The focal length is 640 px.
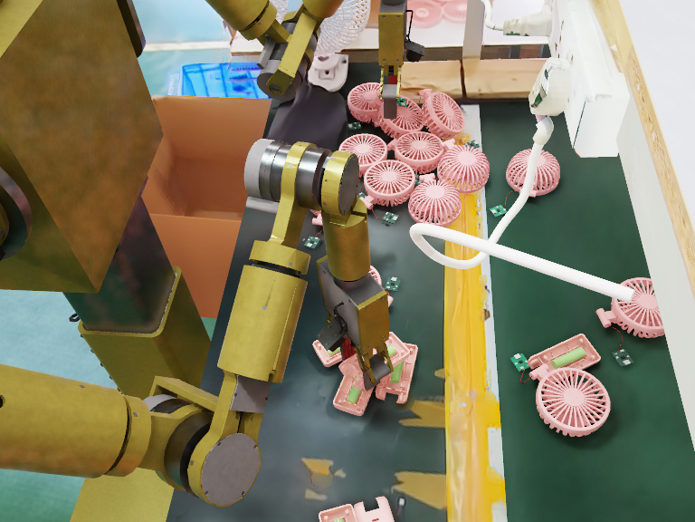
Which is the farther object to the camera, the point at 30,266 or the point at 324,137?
the point at 324,137

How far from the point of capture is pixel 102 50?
74.8cm

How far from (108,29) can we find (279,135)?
1.857 ft

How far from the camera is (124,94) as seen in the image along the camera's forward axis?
0.808 meters

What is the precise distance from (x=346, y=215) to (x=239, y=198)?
5.484 ft

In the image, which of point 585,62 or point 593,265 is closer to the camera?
point 585,62

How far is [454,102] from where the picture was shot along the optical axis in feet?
4.235

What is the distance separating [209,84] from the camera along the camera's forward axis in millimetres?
2376

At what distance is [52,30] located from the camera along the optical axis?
2.105 ft

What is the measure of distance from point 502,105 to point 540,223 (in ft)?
1.071

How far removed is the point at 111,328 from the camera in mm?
980

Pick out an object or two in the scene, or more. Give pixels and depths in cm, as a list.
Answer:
- white power strip (585, 109): 41.7 cm
- white cord (585, 283): 32.9 cm

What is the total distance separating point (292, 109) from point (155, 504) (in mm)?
884

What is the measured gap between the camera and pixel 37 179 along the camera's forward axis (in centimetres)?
62.4

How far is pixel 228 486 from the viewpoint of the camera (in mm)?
614

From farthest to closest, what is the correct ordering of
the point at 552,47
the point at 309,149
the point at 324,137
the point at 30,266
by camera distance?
the point at 324,137 > the point at 30,266 > the point at 309,149 > the point at 552,47

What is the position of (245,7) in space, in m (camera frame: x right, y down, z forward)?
(-0.165, -0.410, 1.032)

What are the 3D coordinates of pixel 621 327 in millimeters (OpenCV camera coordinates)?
(411, 100, 997)
